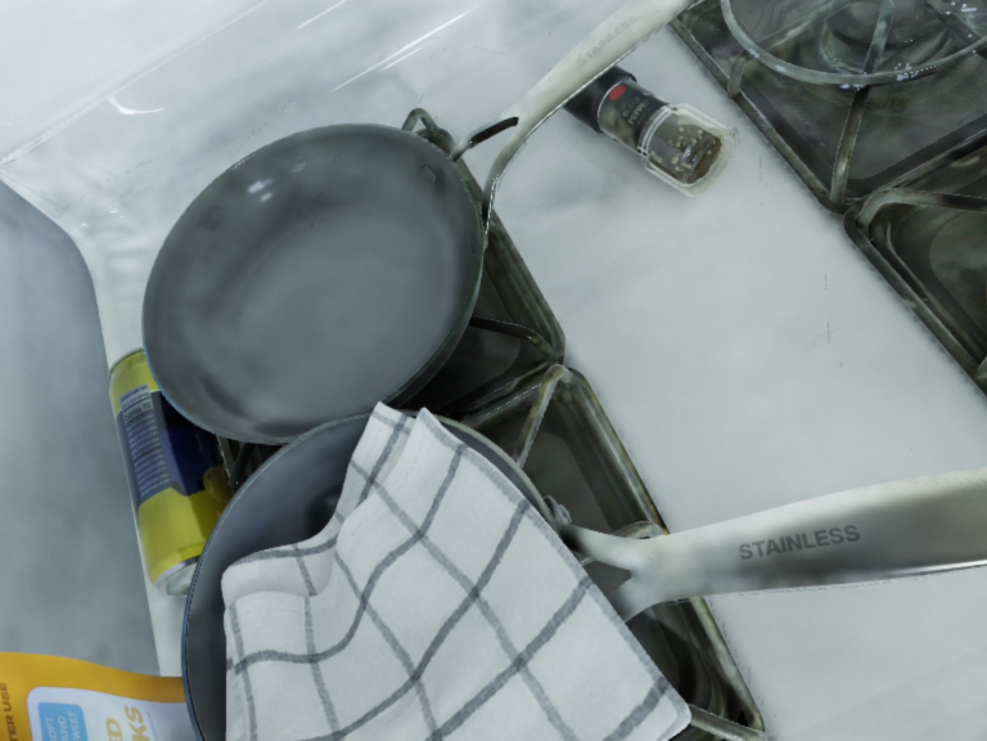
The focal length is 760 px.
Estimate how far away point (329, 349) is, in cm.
44.8
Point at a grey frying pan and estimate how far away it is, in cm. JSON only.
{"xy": [246, 282], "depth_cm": 48.7}
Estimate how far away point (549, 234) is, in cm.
49.3
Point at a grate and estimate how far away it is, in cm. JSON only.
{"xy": [726, 82], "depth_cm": 48.9}
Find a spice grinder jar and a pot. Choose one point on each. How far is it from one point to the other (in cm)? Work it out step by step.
Spice grinder jar: pixel (672, 130), depth ≈ 44.3 cm
Pot: pixel (819, 538), depth ≈ 24.2 cm
Difference in the image plane ≈ 19.2 cm
Depth difference = 44.3 − 24.2 = 20.1 cm
Total distance = √(difference in the image plane² + depth difference²) = √(19.2² + 20.1²) = 27.8 cm
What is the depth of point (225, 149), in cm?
57.9
